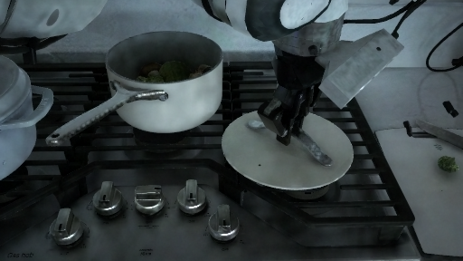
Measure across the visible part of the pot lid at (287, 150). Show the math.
Physical size ≈ 19.8 cm
Endpoints: (222, 148), (353, 153)
Size in the image = √((353 - 222)² + (153 - 148)²) = 131 px
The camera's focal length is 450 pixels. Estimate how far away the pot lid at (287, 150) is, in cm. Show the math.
Depth = focal length × physical size / size in the image = 450 × 19.8 / 131 = 68.0 cm
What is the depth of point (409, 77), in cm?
104.3
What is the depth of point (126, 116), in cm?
75.2
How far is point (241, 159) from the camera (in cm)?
65.8
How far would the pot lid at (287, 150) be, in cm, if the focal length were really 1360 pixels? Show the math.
Depth = focal length × physical size / size in the image = 1360 × 19.8 / 131 = 205.6 cm
